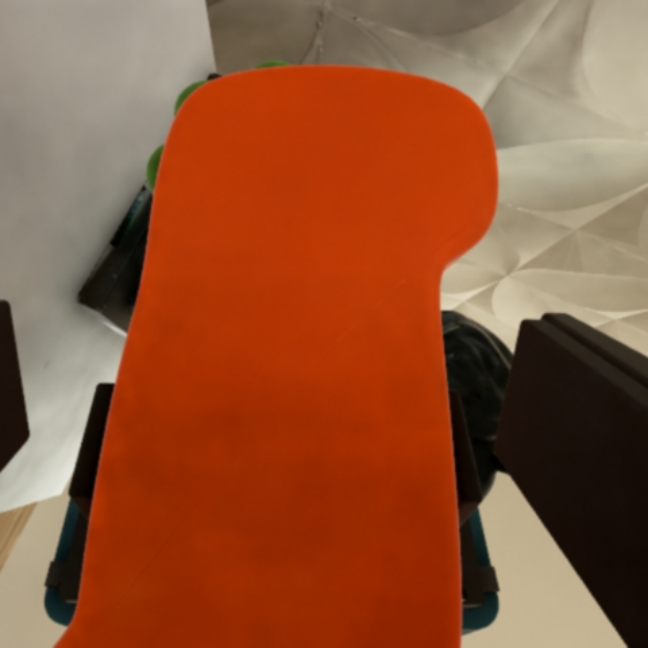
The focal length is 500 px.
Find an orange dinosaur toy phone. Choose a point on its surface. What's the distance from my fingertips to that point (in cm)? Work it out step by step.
Where the fingertips would meet: pixel (266, 379), depth ≈ 7.4 cm
Orange dinosaur toy phone: pixel (315, 474), depth ≈ 8.7 cm
Forward = object depth − fingertip depth = 8.7 − 7.4 = 1.3 cm
Right of the fingertips ≈ 0.8 cm
Down from the fingertips ≈ 1.8 cm
Total distance = √(forward² + right² + down²) = √(1.3² + 0.8² + 1.8²) = 2.4 cm
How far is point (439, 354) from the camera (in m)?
0.092
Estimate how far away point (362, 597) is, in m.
0.084
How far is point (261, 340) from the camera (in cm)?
9.1
